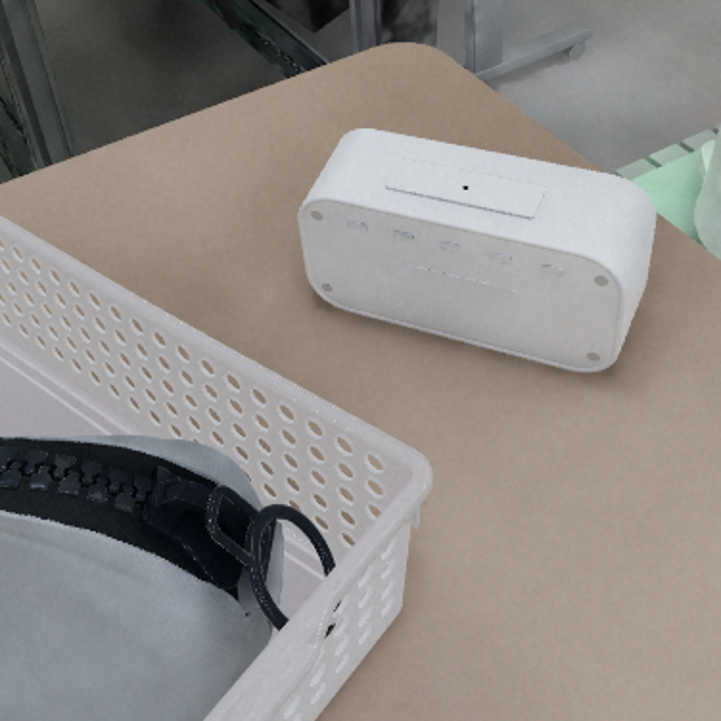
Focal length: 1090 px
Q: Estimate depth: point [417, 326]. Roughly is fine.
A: 48 centimeters.
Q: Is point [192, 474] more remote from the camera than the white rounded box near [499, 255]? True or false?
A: False.
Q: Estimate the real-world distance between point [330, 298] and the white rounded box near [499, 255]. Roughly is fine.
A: 9 centimeters.
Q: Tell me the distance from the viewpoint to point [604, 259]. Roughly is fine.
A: 41 centimeters.
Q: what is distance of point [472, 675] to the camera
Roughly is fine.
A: 37 centimeters.
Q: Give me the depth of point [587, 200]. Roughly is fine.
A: 42 centimeters.
